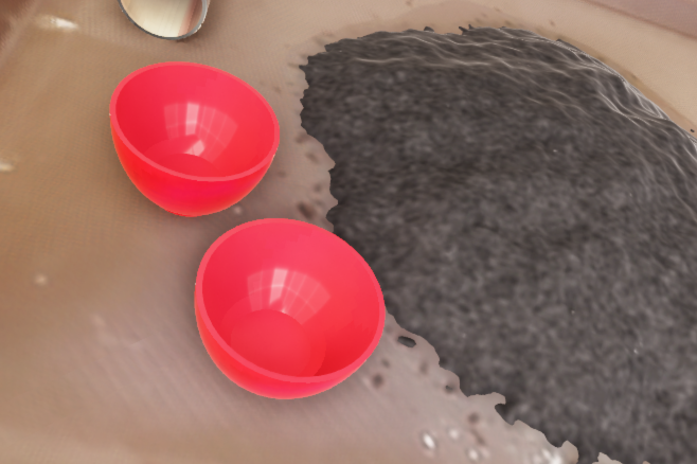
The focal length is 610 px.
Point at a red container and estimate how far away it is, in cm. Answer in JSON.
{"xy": [284, 291], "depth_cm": 15.4}
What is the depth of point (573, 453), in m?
0.16
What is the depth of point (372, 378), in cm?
15.6
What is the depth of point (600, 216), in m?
0.18
